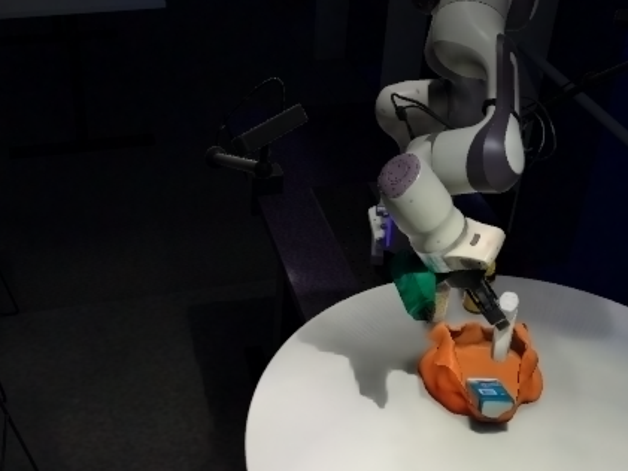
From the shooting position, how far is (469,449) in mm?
1554

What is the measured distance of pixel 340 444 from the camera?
1543 millimetres

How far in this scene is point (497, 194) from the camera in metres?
2.49

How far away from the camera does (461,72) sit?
1.54 meters

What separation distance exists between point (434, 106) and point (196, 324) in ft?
5.73

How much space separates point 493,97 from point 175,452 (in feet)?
6.10

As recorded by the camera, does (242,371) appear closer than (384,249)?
No

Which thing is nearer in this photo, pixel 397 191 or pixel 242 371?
pixel 397 191

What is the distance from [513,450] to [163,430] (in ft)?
5.46

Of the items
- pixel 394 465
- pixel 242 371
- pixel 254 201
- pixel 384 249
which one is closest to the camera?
pixel 394 465

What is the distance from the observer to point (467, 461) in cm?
153.3

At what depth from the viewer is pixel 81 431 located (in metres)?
2.97

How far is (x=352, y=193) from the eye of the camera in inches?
93.37

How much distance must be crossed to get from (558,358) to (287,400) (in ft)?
1.65

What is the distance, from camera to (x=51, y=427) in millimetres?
2979

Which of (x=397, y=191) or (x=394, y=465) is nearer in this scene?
(x=397, y=191)

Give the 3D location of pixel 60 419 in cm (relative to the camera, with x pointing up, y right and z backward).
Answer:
(-58.0, -79.8, -300.8)

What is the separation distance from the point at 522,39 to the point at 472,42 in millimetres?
1908

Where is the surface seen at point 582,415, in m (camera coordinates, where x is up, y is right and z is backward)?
(-0.301, 0.449, -1.635)

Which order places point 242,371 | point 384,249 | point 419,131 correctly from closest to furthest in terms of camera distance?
point 419,131 → point 384,249 → point 242,371

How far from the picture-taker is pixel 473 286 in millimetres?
1480

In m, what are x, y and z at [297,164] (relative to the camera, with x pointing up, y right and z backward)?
(0.181, -0.042, -2.492)

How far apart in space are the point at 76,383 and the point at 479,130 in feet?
6.97
